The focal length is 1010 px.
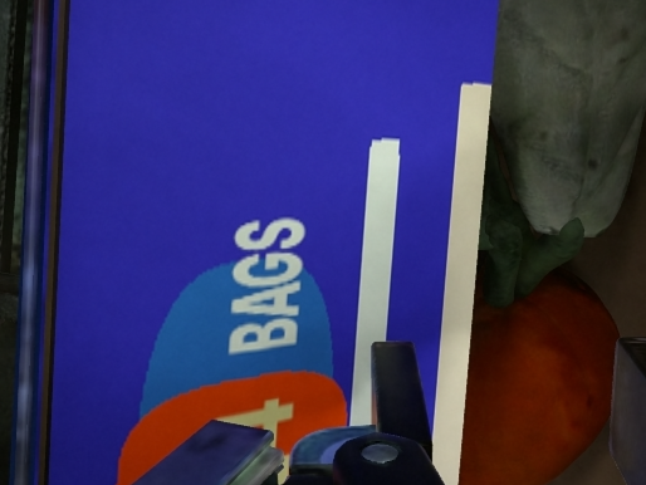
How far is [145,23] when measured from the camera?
0.15 metres

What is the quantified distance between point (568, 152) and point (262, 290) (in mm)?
119

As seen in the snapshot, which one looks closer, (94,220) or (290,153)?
(94,220)

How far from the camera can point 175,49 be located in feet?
0.51

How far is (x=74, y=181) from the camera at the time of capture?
0.15 meters

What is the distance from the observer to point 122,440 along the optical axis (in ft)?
0.53

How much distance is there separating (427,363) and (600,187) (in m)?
0.09

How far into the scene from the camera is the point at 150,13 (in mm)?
153

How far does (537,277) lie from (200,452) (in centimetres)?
19.9

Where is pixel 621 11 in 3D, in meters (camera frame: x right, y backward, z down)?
(0.077, -0.256, -0.059)

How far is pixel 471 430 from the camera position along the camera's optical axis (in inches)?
11.62

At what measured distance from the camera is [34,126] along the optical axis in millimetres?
143

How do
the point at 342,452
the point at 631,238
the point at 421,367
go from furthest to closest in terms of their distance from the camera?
the point at 631,238, the point at 421,367, the point at 342,452

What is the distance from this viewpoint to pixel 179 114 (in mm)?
158

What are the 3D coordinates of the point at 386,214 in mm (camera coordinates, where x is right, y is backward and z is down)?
(12, -190, -5)

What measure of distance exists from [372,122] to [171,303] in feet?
0.17

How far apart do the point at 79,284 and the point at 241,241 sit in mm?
29

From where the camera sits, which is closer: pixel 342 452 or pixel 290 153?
pixel 342 452

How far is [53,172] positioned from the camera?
0.481 ft

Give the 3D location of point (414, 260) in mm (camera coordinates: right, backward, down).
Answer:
(18, -197, 4)

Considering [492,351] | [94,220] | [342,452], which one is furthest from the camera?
[492,351]

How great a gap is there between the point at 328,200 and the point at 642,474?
0.07 meters

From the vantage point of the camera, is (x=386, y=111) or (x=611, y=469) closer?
(x=386, y=111)
